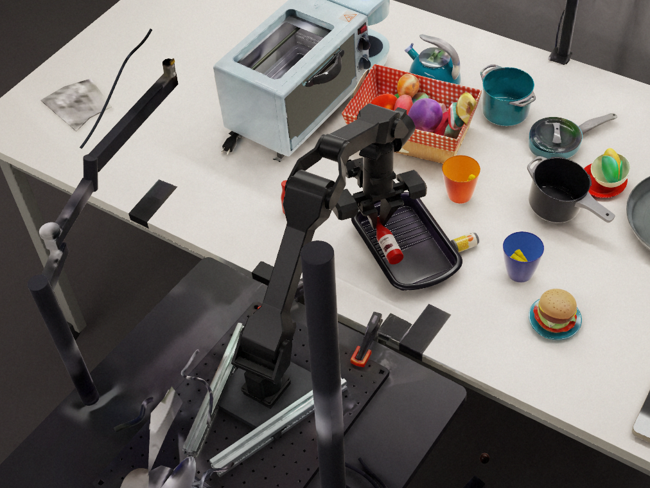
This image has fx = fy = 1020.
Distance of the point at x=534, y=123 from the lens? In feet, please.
Roughly 7 ft
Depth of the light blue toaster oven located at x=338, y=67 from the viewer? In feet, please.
Roughly 7 ft
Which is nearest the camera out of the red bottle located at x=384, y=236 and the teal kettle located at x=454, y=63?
The red bottle
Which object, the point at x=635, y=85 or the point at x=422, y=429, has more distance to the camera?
The point at x=635, y=85
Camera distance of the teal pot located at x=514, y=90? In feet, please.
Roughly 8 ft
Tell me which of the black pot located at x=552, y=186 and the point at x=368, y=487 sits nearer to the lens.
The point at x=368, y=487
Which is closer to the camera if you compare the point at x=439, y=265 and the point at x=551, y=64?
The point at x=439, y=265
